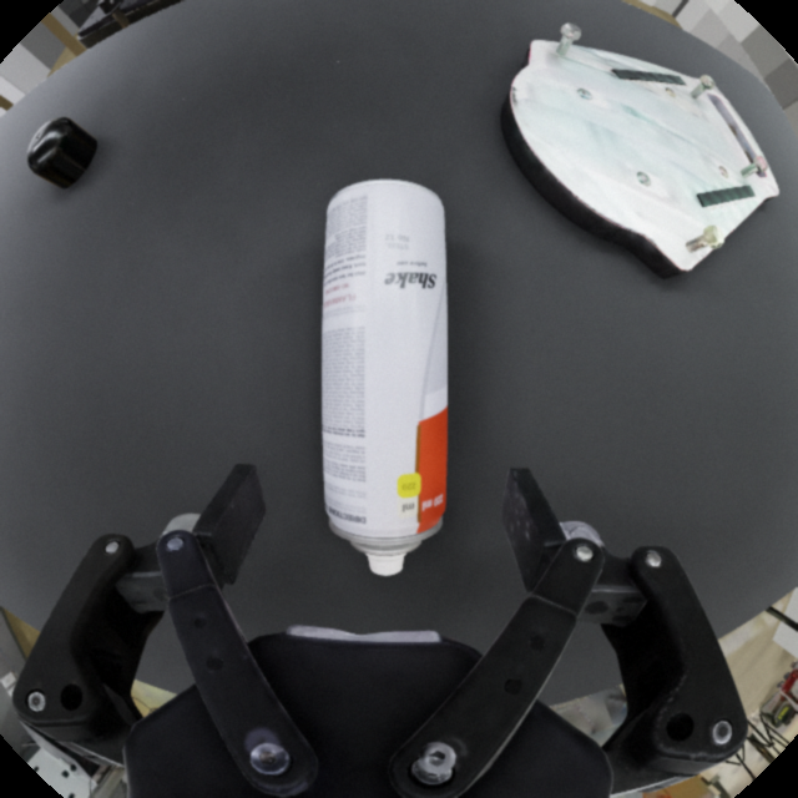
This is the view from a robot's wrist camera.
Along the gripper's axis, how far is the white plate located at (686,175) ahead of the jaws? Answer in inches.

3.4 in

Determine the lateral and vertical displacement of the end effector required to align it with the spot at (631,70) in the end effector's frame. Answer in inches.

Right: 7.1 in and up: 9.6 in

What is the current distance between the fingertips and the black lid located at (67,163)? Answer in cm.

32.7 cm

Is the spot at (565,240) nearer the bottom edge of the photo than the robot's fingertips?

No

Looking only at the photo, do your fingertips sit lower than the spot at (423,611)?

No

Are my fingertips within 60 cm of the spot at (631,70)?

Yes

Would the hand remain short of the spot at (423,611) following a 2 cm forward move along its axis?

No

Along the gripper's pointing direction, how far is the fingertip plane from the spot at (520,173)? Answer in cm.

9.9 cm

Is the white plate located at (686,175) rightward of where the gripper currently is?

Yes

